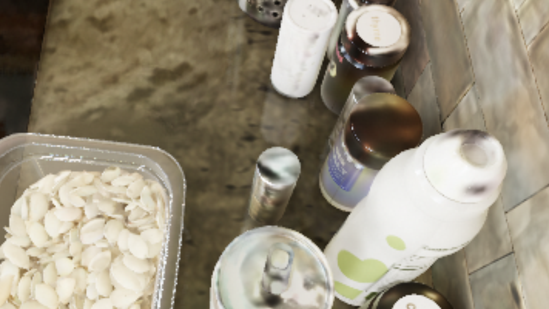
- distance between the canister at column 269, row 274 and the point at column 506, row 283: 0.119m
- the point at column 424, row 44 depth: 0.407m
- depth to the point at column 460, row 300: 0.343m
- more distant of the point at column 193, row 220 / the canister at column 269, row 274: The point at column 193, row 220
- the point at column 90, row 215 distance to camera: 0.371m
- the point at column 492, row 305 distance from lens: 0.308m
